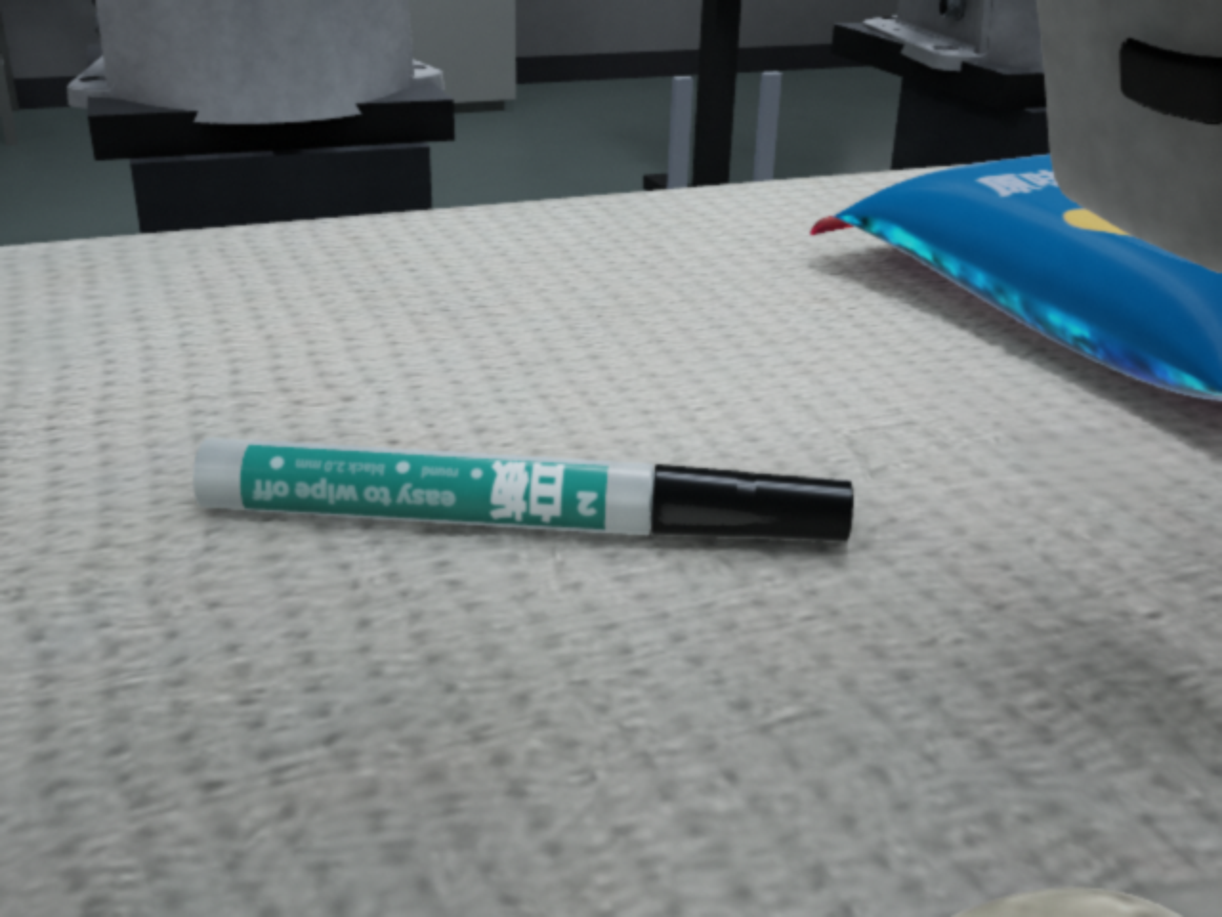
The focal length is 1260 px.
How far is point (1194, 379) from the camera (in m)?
0.334
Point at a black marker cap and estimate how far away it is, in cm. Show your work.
Location: (747, 514)
Edges: (653, 499), (853, 507)
Span in the image = √((853 - 653)² + (507 - 499)²) = 200 px
Physical span ≈ 4.4 cm
Depth = focal length × physical span / span in the image = 1260 × 4.4 / 200 = 27.7 cm
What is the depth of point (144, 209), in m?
0.588
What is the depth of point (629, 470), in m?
0.279
